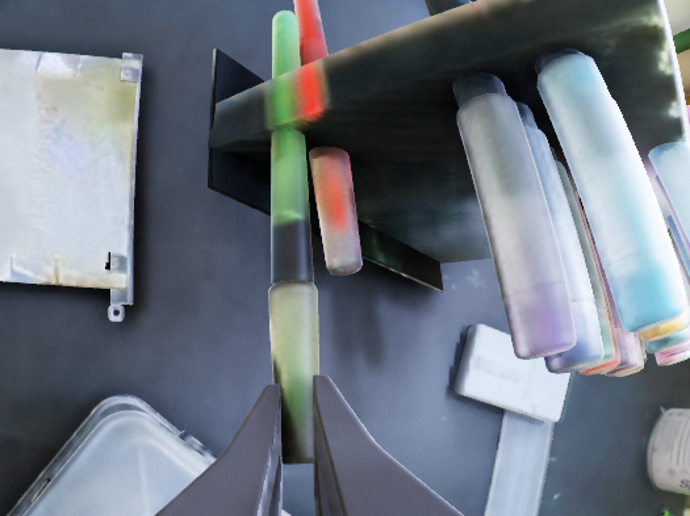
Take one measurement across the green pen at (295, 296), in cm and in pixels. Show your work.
Physical span ~ 1.1 cm
Edges: (268, 297), (317, 296)
Span in the image = sqrt((317 - 268)**2 + (297 - 296)**2) = 49 px
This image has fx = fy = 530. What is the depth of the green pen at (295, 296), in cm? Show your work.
Depth = focal length * physical span / span in the image = 530 * 1.1 / 49 = 11.9 cm
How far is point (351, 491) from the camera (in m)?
0.06
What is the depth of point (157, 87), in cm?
21.2
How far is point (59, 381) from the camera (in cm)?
17.6
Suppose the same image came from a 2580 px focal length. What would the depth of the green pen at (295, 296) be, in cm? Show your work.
Depth = focal length * physical span / span in the image = 2580 * 1.1 / 49 = 57.9 cm
